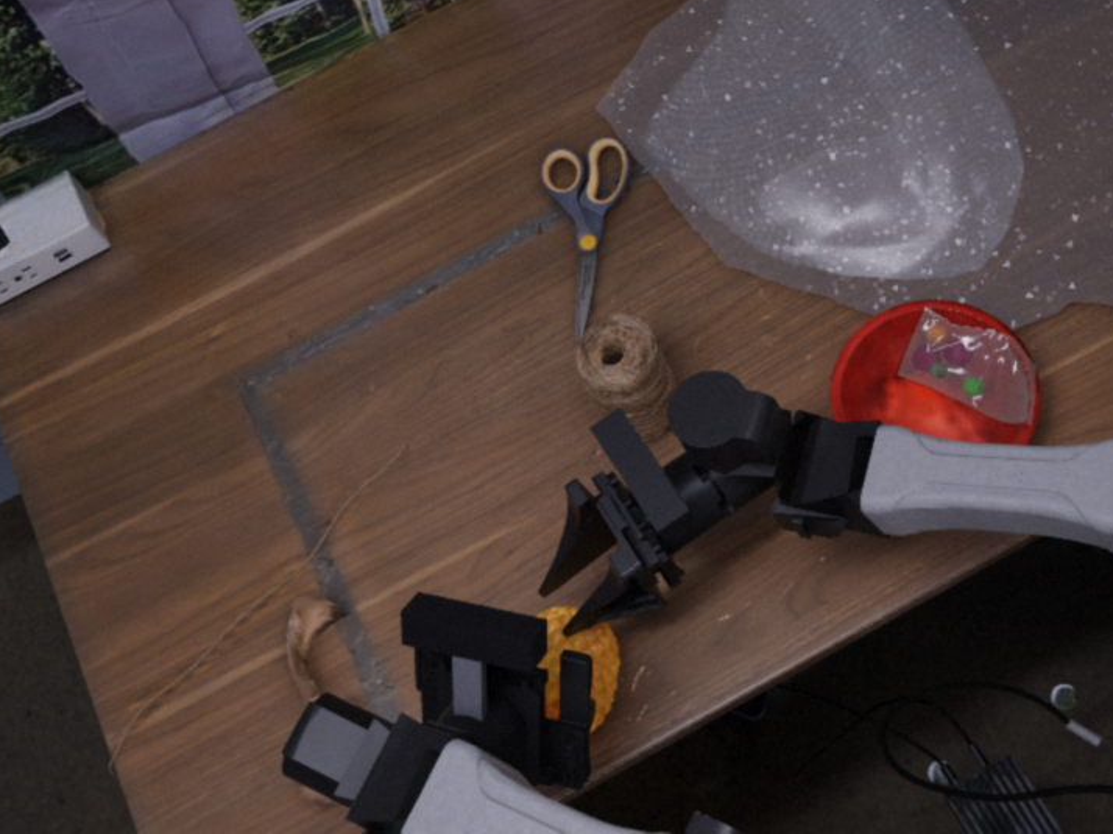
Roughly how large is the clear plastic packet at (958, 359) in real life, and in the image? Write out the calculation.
Physical span ≈ 10.8 cm
Edge pixels: (910, 340), (1034, 390)
Apparent span = √((1034 − 910)² + (390 − 340)²) = 134 px
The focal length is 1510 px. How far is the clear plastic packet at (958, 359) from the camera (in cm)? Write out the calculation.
Distance from the camera = focal length × physical span ÷ apparent span = 1510 × 10.8 ÷ 134 = 121.7 cm
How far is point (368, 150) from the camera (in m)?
1.431
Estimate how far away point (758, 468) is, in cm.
103.6
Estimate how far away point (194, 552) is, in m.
1.288
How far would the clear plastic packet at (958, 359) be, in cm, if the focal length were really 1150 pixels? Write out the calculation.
Distance from the camera = focal length × physical span ÷ apparent span = 1150 × 10.8 ÷ 134 = 92.7 cm
